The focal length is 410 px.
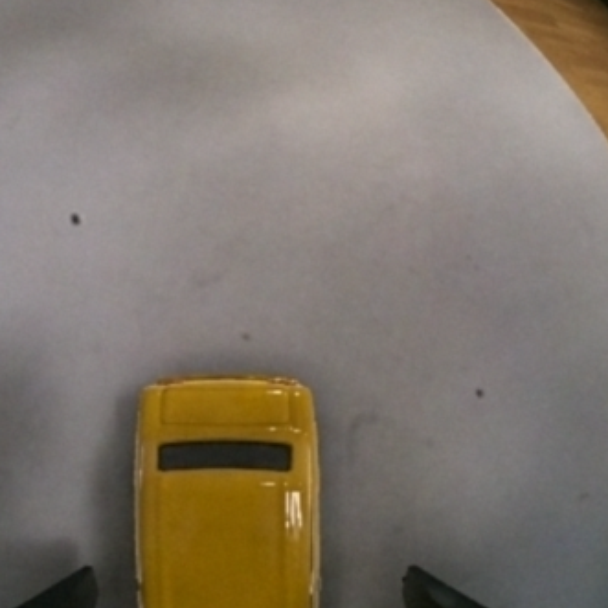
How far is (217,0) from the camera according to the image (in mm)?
173

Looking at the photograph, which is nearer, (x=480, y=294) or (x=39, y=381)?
(x=39, y=381)

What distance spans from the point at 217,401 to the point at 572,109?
0.820 ft

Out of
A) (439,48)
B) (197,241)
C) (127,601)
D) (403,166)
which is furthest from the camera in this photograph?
(439,48)

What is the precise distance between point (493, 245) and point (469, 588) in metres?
0.120

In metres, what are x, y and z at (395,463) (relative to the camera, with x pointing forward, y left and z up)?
(0.112, -0.028, -0.046)

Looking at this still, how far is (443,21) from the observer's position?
196mm

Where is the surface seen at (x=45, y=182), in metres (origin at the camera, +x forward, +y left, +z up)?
(0.124, 0.094, 0.046)

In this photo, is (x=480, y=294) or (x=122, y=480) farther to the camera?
(x=480, y=294)

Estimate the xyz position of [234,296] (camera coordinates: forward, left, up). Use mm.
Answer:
(121, 21, 2)

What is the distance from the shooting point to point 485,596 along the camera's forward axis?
0.101 meters

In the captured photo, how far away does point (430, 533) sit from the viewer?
10.6cm

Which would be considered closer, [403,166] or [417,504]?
[417,504]

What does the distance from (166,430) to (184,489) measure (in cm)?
1.9

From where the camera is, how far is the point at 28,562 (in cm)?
8.3

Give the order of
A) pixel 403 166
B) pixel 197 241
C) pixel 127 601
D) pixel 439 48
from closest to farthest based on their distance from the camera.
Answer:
1. pixel 127 601
2. pixel 197 241
3. pixel 403 166
4. pixel 439 48

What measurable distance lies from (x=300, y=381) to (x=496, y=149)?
0.135 metres

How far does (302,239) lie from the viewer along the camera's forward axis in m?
0.130

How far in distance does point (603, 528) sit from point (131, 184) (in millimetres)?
221

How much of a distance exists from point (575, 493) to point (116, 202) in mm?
195

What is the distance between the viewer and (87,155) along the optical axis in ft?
0.426

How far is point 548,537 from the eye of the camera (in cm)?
11.0

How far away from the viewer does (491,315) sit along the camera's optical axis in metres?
0.133
